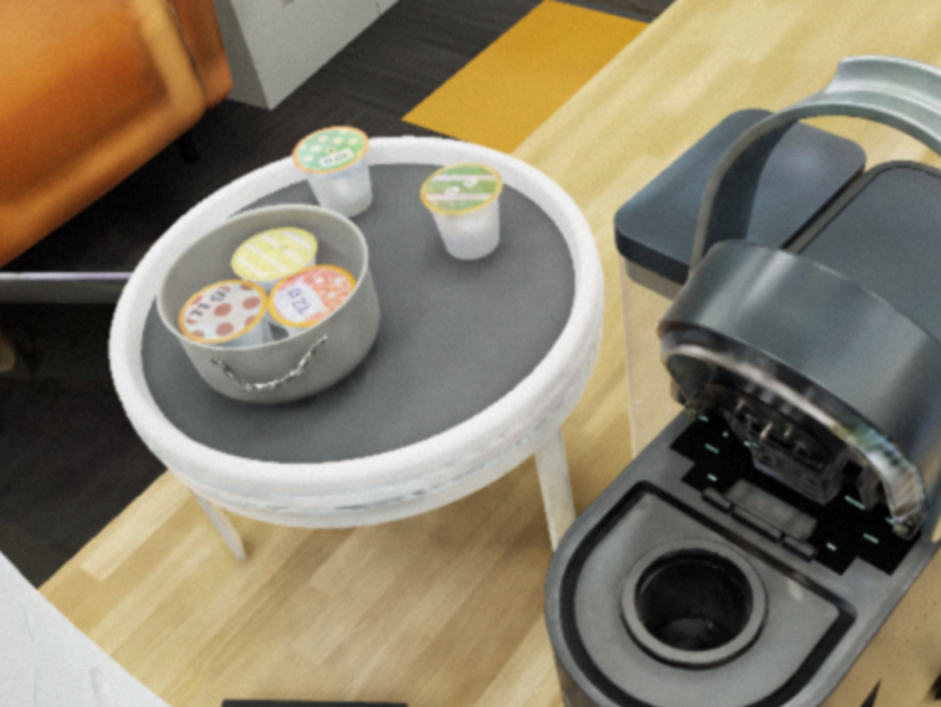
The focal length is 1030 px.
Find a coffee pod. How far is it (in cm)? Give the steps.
Position in the image: (476, 228)
Edge pixels: (461, 162), (461, 259)
Apparent size = 259 - 162 = 97 px
Actual size ≈ 6.0 cm
Distance from the camera = focal length × actual size / apparent size = 1030 × 6.0 / 97 = 63.7 cm
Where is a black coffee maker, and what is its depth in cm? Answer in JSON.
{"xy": [857, 406], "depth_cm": 31.3}
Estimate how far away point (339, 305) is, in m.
0.555
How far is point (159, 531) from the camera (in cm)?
78.6
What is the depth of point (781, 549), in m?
0.401
